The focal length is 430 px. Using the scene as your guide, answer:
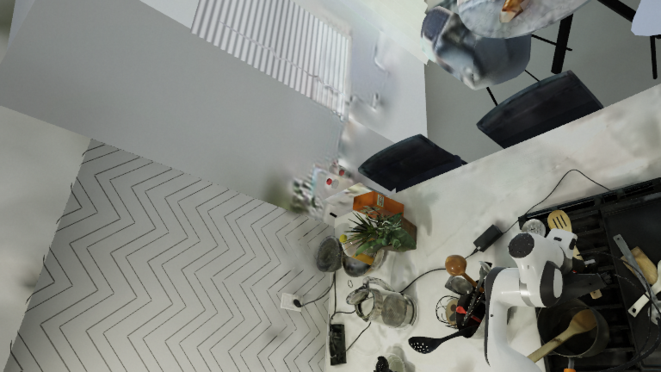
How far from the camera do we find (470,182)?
1.850 m

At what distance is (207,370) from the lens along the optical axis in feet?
5.921

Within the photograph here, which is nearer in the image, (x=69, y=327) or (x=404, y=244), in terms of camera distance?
(x=69, y=327)

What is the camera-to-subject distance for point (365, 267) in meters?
2.178

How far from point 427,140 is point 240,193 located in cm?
99.1

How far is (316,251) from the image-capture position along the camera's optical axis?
2381mm

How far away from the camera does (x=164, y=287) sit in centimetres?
180.1

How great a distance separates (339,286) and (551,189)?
1192 millimetres

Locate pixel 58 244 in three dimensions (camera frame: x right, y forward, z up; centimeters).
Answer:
(-102.5, 160.3, -22.2)

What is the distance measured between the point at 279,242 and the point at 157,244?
629 millimetres

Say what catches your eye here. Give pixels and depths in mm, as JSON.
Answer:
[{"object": "electric kettle", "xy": [387, 300], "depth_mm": 1760}, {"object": "wooden utensil", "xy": [550, 217], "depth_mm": 1380}, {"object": "black power adapter", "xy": [489, 241], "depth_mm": 1647}]

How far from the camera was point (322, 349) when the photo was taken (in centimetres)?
220.3

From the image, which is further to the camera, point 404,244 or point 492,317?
point 404,244

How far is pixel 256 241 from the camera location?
215.5 cm

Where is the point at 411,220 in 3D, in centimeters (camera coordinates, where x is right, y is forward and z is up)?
(39.1, 204.8, -16.7)

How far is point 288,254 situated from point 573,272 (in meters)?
1.444

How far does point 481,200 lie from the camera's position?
1.774 metres
